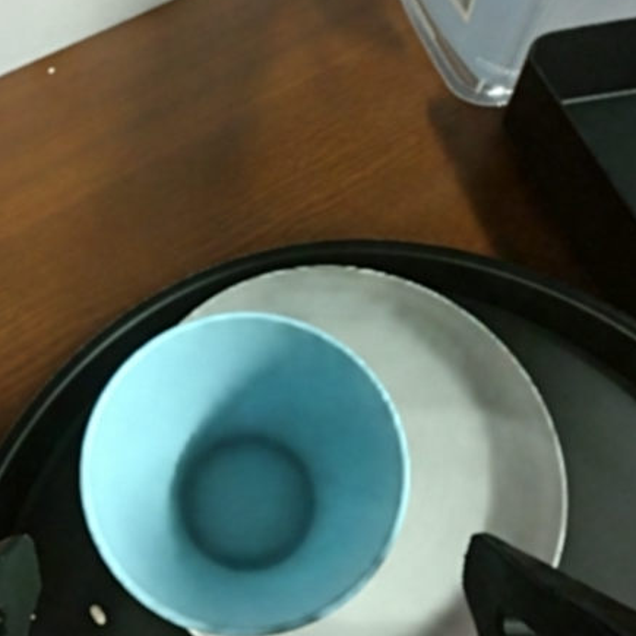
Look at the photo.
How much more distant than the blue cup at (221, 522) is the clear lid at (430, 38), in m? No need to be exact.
0.22m
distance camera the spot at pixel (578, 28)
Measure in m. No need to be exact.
0.32m
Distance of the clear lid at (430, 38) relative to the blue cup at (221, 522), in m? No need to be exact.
0.37m
